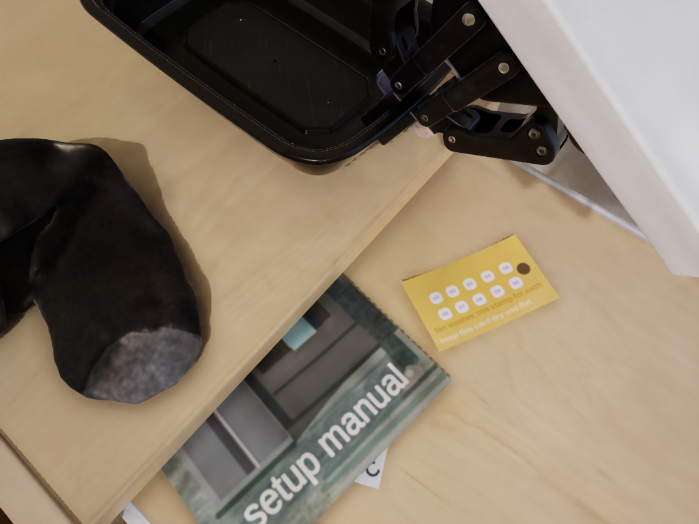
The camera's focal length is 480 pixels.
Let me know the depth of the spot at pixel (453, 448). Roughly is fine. 27 centimetres
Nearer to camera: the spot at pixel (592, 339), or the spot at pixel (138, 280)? the spot at pixel (138, 280)
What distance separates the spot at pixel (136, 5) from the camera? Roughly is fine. 33 centimetres
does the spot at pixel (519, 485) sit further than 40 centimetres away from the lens no
